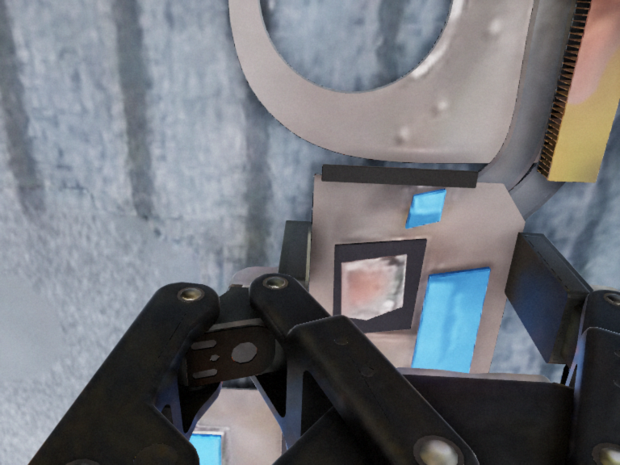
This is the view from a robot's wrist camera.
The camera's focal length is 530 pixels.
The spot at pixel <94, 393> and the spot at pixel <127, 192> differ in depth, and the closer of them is the spot at pixel <94, 393>.
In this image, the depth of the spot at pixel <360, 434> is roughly 8 cm.
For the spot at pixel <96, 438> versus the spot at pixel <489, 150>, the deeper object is the spot at pixel <489, 150>.
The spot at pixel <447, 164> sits 16 cm from the camera.
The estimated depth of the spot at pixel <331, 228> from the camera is 16 cm.
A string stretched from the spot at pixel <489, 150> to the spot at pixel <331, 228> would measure 5 cm.
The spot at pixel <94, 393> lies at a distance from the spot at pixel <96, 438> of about 1 cm.
